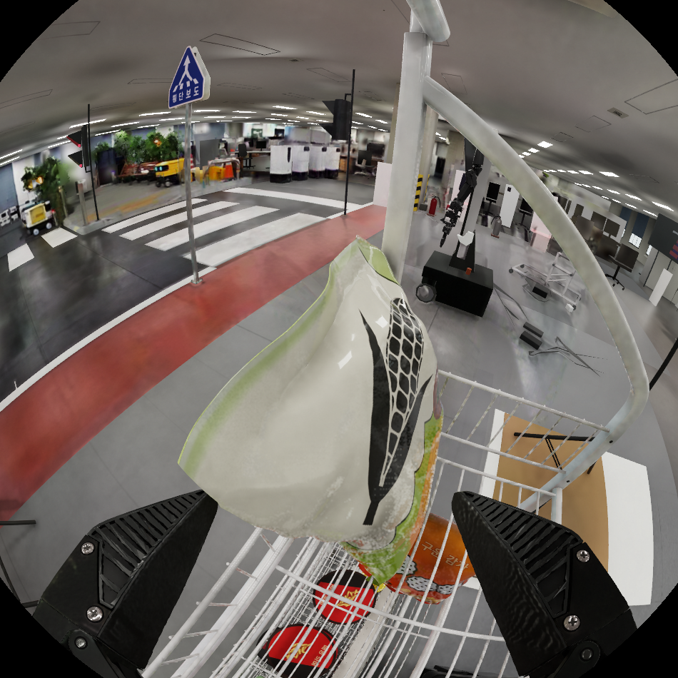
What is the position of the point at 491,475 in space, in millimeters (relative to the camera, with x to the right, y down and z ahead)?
(158, 144, 251)

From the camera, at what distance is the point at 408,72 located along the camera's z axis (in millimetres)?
118

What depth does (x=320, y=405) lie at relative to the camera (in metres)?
0.094

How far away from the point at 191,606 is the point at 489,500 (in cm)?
117.6

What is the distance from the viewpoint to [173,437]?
1169mm

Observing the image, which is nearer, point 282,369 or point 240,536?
point 282,369

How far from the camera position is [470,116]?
121 mm

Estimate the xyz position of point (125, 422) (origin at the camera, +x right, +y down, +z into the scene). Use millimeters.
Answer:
(-1097, 436, 1171)

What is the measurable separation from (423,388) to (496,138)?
15.3 centimetres

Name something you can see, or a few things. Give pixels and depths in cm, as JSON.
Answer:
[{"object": "white wire rack", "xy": [599, 287], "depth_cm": 13.2}]

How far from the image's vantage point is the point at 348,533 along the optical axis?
0.096 m

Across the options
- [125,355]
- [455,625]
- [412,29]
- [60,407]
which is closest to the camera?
[412,29]

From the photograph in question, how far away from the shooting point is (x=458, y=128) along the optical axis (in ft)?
0.424

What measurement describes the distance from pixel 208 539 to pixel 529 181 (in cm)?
126.9

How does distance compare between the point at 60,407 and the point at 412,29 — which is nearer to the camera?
the point at 412,29

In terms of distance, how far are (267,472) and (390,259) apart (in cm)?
16.4

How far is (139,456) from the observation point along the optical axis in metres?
1.051

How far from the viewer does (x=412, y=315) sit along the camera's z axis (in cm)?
16.8
